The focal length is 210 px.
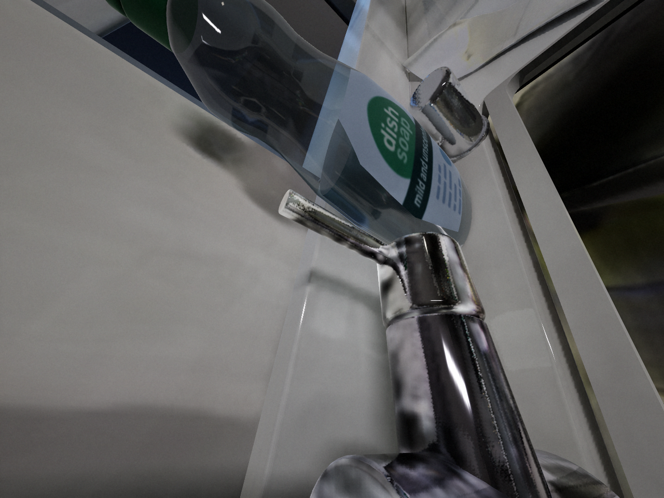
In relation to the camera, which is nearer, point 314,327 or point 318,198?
point 314,327

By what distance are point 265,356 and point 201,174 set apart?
4.35 inches

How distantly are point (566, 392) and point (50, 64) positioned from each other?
11.19 inches

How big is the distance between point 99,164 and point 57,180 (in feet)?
0.053

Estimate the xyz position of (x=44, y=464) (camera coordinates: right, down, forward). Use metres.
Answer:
(-0.091, 0.068, 0.067)

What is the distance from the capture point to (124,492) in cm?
7.4

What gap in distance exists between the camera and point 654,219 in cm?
21.1

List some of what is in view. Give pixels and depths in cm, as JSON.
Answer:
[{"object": "tap lever", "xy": [409, 260], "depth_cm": 8.9}]

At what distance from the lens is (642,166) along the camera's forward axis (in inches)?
9.08

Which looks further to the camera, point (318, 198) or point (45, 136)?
point (318, 198)

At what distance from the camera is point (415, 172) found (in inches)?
5.03

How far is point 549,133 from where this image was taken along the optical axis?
0.724 ft

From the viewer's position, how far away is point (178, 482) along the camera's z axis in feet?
0.268

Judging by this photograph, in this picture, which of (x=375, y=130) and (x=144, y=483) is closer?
(x=144, y=483)

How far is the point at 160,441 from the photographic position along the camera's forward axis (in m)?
0.082

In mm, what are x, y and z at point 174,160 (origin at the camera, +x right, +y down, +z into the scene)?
(-89, -50, 120)

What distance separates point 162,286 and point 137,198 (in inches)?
1.80

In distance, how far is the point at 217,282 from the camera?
0.367 feet
